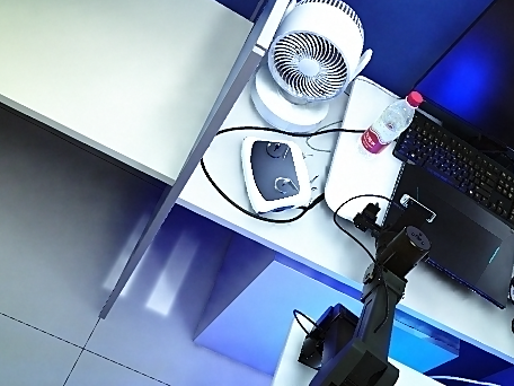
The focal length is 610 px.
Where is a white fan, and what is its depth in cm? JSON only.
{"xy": [327, 58], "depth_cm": 131.1}
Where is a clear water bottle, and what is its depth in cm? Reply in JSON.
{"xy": [383, 124], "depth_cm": 139.4}
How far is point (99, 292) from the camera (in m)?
1.832
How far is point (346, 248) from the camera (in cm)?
139.9
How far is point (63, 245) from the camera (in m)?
1.852
